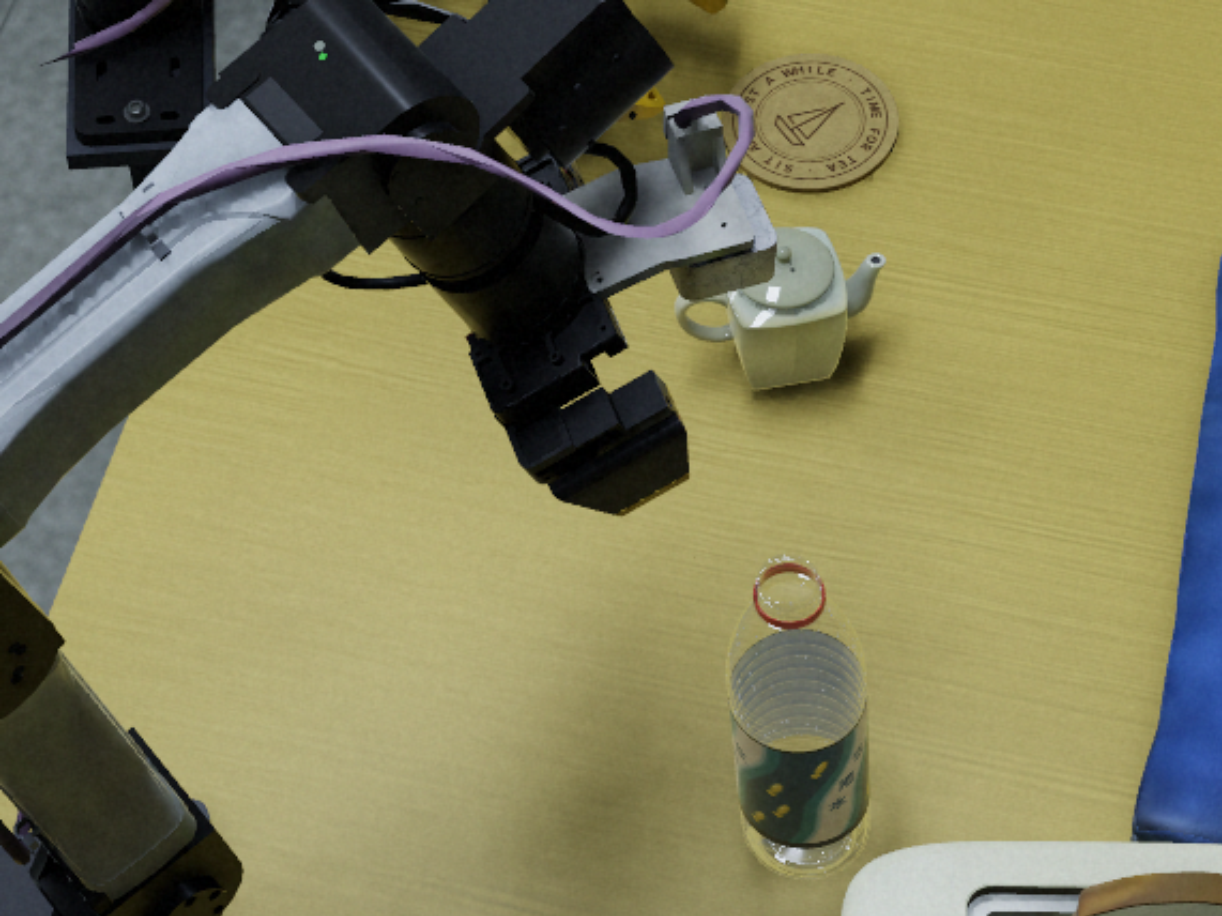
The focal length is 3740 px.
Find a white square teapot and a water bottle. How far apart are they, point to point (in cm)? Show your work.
White square teapot: pixel (756, 337), depth: about 188.1 cm
Water bottle: pixel (822, 812), depth: about 171.1 cm
Difference in the image plane: about 22.7 cm
Depth difference = 188.1 - 171.1 = 17.0 cm
Straight-line distance = sqrt(difference in the image plane^2 + depth difference^2) = sqrt(22.7^2 + 17.0^2) = 28.4 cm
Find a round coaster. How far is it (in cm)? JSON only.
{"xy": [820, 146], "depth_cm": 202.0}
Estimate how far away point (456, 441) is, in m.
1.917
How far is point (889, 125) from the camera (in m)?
2.028
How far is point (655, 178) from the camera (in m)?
1.513
